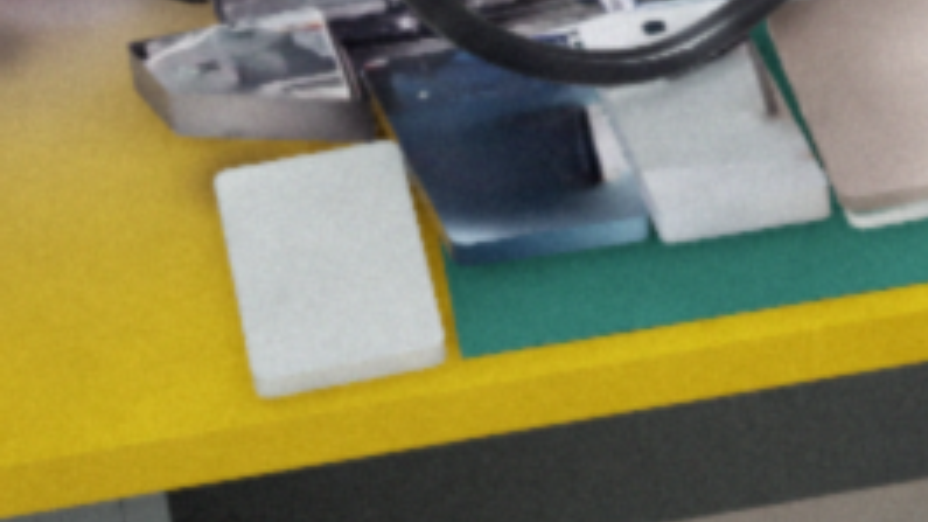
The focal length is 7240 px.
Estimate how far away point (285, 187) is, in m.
2.884
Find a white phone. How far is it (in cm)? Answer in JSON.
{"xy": [376, 313], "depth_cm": 280.4}
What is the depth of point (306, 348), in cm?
278.8
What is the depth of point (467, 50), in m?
2.851
